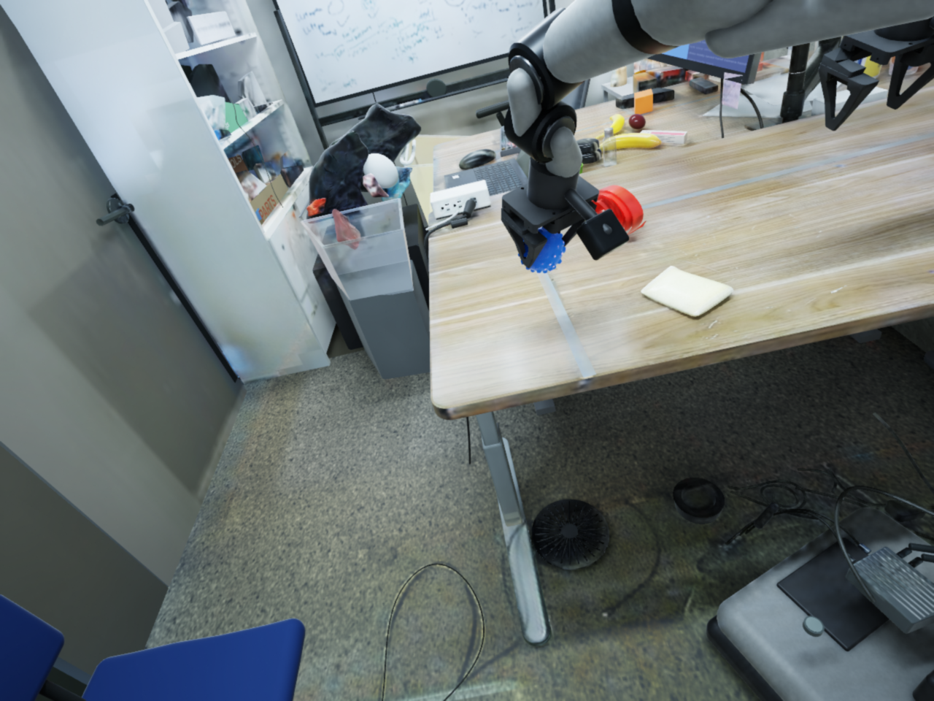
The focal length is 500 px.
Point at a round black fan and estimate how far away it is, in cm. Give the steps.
Location: (556, 532)
Opposite edges: (532, 534), (609, 534)
Size in pixels = 609 - 532 = 77 px
Real size ~ 21.6 cm
Depth = focal length * real size / size in pixels = 500 * 21.6 / 77 = 140.3 cm
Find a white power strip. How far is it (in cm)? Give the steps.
Location: (444, 209)
Opposite edges: (432, 206), (488, 193)
Size in pixels = sqrt((488 - 432)**2 + (206 - 193)**2) = 57 px
Real size ~ 13.9 cm
Depth = focal length * real size / size in pixels = 500 * 13.9 / 57 = 121.9 cm
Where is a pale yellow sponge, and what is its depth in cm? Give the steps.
Location: (687, 300)
Opposite edges: (652, 280), (718, 303)
Size in pixels = sqrt((718 - 652)**2 + (303 - 280)**2) = 70 px
Real size ~ 10.8 cm
Depth = focal length * real size / size in pixels = 500 * 10.8 / 70 = 77.1 cm
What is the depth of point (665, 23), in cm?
28.2
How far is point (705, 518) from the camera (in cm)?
135.0
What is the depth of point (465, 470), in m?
1.706
